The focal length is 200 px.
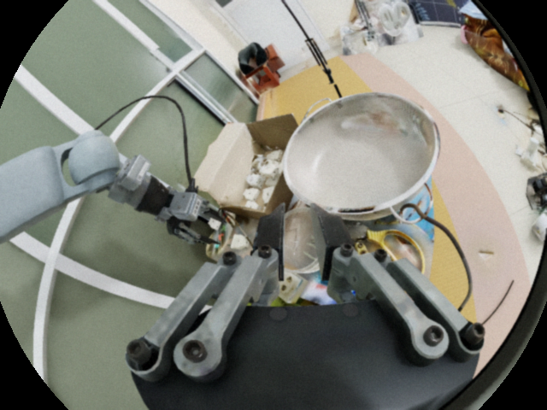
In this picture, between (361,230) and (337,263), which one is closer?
(337,263)

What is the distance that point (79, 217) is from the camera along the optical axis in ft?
1.156

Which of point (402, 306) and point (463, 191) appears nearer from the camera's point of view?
point (402, 306)

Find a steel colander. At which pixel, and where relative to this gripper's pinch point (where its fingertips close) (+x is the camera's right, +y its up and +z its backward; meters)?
(345,165), offset (0.133, 0.083, -0.253)

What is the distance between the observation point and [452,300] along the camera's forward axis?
0.348 meters

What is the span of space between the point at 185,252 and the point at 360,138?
0.644 m

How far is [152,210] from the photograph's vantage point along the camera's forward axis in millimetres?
296

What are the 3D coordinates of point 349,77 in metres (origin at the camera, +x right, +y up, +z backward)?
(0.523, 0.873, -1.102)

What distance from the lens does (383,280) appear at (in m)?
0.048

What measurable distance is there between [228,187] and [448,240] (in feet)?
2.175

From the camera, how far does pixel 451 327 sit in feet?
0.093

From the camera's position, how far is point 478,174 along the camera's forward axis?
0.428 m

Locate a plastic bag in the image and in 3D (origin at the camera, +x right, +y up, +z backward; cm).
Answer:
(349, 38), at (67.5, 147.5, -123.5)

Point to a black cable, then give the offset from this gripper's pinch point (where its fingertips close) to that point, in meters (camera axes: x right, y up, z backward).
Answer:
[470, 285], offset (0.216, -0.095, -0.001)

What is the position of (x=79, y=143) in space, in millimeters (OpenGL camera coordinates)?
(-282, 90, -183)

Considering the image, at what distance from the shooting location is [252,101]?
1.575 m

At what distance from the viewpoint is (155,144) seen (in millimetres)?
646

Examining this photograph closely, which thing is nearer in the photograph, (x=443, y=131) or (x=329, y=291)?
(x=329, y=291)

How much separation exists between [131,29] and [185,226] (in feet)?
3.664

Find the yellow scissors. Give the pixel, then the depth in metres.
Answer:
[376, 236], 0.288 metres

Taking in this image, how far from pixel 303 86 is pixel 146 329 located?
170.7 centimetres
